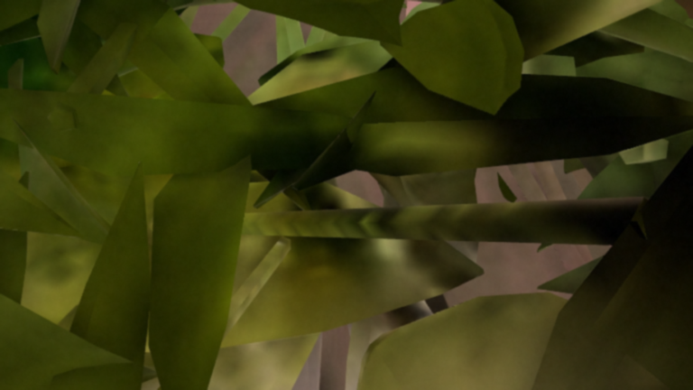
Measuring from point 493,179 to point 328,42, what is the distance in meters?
0.08

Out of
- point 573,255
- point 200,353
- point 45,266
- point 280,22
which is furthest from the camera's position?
point 280,22

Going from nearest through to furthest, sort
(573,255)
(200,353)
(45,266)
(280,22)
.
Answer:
(200,353) → (45,266) → (573,255) → (280,22)

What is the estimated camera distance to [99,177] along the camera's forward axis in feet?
0.26

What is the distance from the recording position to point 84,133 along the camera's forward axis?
0.102ft

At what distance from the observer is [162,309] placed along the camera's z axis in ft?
0.08

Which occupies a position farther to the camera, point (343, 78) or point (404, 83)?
point (343, 78)

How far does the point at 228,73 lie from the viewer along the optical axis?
0.650 feet

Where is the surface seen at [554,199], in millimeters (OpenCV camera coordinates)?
(44, 1, 153)

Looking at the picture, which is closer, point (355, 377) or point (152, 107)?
point (152, 107)

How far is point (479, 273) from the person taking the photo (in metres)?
0.07

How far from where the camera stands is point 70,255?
70 mm

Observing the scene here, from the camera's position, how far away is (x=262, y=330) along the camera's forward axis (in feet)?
0.21

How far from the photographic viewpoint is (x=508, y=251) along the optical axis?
15.5 cm

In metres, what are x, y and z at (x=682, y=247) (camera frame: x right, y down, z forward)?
(0.009, 0.001, 0.020)

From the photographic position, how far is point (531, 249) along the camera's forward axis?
6.12 inches

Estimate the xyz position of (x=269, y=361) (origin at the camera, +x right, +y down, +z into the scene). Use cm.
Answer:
(-0.9, 2.0, 8.6)

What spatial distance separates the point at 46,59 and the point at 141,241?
0.06 meters

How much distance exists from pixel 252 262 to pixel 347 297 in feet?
0.04

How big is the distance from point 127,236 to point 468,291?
0.417 ft

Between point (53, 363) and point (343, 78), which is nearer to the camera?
point (53, 363)

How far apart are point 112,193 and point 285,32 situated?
0.13 metres

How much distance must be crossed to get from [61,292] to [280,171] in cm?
4.1
